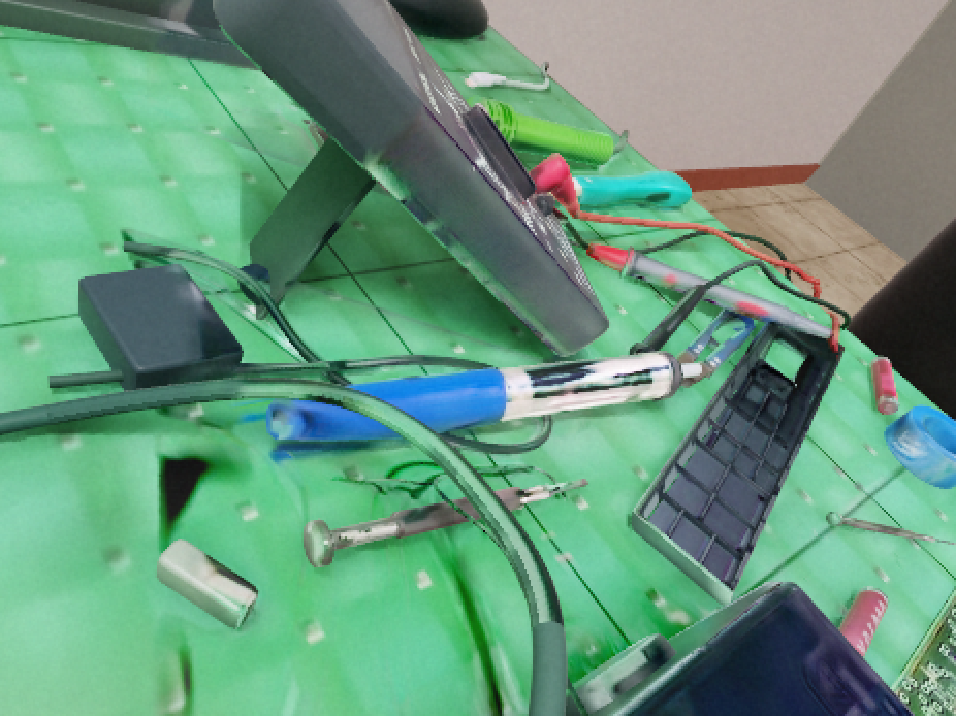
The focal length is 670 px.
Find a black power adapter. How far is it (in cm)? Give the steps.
Position in the image: (164, 320)
Endpoints: (90, 334), (220, 319)
Size in pixels = √((220 - 90)² + (334 - 319)²) = 131 px
Actual size ≈ 4.0 cm
Distance = focal length · actual size / size in pixels = 670 · 4.0 / 131 = 20.5 cm
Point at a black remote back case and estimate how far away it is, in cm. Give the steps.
Position in the image: (773, 428)
Endpoints: (687, 431), (786, 476)
Size in pixels = √((786 - 687)² + (476 - 431)²) = 109 px
Actual size ≈ 4.6 cm
Distance = focal length · actual size / size in pixels = 670 · 4.6 / 109 = 28.3 cm
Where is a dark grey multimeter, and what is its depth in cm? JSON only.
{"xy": [469, 192], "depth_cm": 20.8}
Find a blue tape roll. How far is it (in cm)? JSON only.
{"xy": [921, 448], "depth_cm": 31.9}
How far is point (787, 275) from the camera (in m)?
0.433
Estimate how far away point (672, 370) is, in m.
0.276
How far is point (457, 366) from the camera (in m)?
0.264
